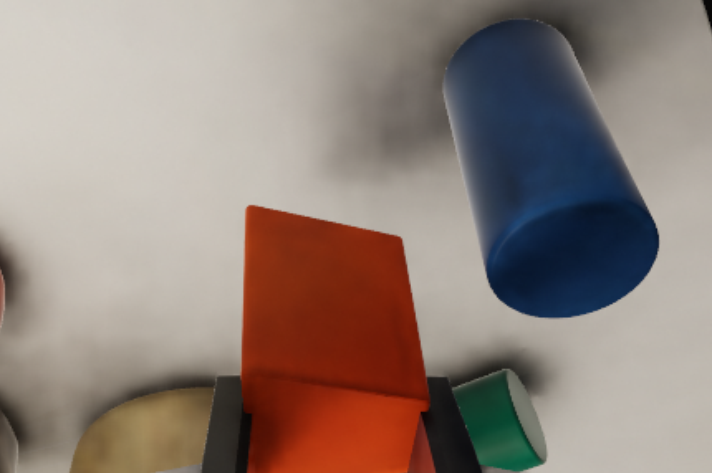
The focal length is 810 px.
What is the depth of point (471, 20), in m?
0.17
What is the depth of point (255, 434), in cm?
14.0
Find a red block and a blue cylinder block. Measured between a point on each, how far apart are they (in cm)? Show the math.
Red block: at (318, 323), depth ≈ 13.9 cm
Blue cylinder block: at (562, 189), depth ≈ 13.2 cm
Gap across the image ≈ 4.6 cm
Depth gap = 13.9 - 13.2 = 0.7 cm
Total distance = sqrt(gap across the image^2 + depth gap^2) = sqrt(4.6^2 + 0.7^2) = 4.7 cm
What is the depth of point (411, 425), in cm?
14.0
